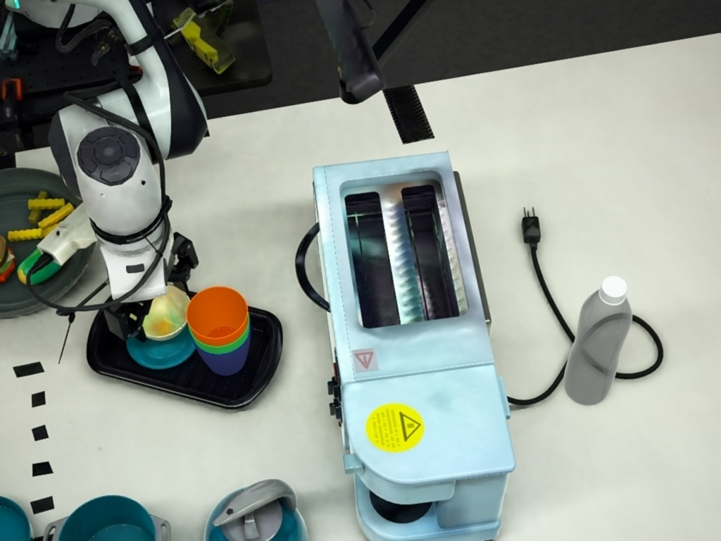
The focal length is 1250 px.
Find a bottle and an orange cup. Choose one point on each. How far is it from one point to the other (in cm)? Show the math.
Bottle: at (595, 372), depth ≈ 155.1 cm
Orange cup: at (205, 320), depth ≈ 162.6 cm
Difference in the image plane ≈ 49.6 cm
Depth difference = 162.6 − 155.1 = 7.5 cm
Straight-line distance = √(difference in the image plane² + depth difference²) = √(49.6² + 7.5²) = 50.2 cm
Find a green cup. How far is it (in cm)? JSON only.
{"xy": [232, 346], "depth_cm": 157.4}
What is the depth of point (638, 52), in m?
1.972
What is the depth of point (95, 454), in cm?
159.7
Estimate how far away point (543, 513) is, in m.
1.544
